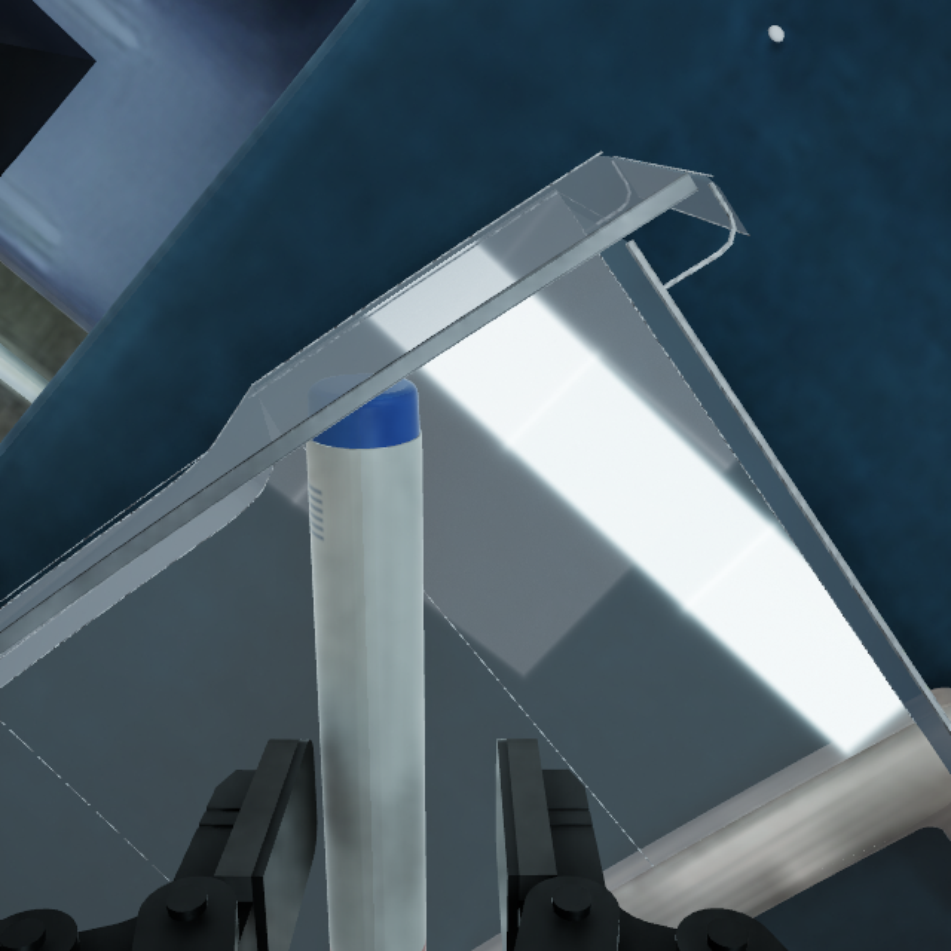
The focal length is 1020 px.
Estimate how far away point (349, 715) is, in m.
0.17
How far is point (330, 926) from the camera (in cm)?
18.5
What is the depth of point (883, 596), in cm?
19.1
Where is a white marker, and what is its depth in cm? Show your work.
Location: (372, 786)
Edges: (316, 666), (423, 664)
Apparent span = √((423 − 316)² + (666 − 664)²) = 107 px
True span ≈ 1.7 cm
Depth = focal length × true span ÷ apparent span = 1020 × 1.7 ÷ 107 = 16.2 cm
